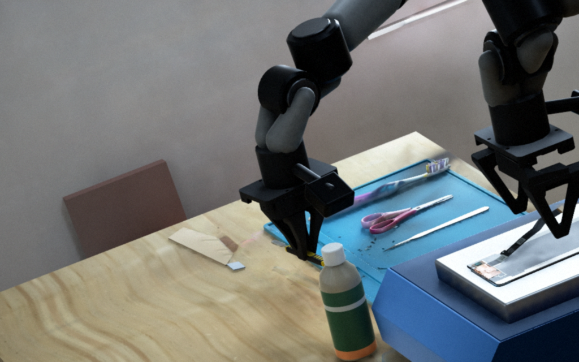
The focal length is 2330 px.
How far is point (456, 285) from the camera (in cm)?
242.3
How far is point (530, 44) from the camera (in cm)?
224.4
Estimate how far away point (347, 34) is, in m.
2.688
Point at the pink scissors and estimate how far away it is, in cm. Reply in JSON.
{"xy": [383, 221], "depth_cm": 285.3}
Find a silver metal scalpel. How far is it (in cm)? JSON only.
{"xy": [447, 223], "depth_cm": 280.4}
